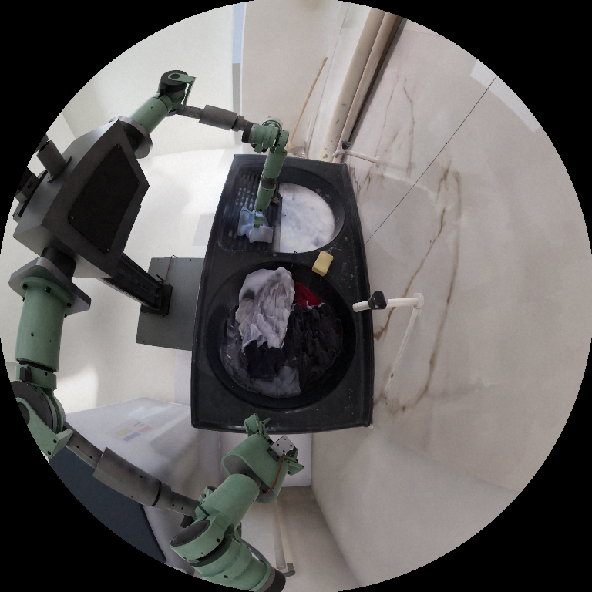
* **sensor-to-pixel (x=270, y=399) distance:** 58.3 cm
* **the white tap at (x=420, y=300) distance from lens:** 38.3 cm
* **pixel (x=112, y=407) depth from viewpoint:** 67.2 cm
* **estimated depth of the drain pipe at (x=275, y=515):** 66.1 cm
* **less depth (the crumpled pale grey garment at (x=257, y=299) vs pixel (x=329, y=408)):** Pixel (x=329, y=408)
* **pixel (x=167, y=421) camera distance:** 75.6 cm
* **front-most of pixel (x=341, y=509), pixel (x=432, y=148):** Pixel (x=432, y=148)
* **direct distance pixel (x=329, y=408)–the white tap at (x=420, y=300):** 40.5 cm
